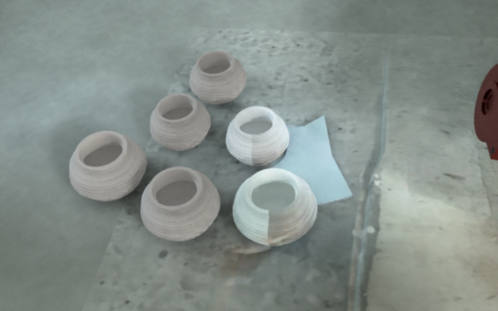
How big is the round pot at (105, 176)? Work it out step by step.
Actual size ≈ 11.1 cm
Edges: (91, 199), (123, 134)
Apparent size = √((123 − 91)² + (199 − 134)²) = 72 px
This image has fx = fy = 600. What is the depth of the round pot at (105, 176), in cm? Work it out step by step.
Distance from the camera = focal length × actual size / apparent size = 600 × 11.1 / 72 = 92.5 cm
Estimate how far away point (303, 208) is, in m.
0.835
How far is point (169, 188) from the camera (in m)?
0.925
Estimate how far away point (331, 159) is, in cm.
95.7
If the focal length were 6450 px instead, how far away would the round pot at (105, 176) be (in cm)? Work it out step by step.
Distance from the camera = focal length × actual size / apparent size = 6450 × 11.1 / 72 = 994.4 cm
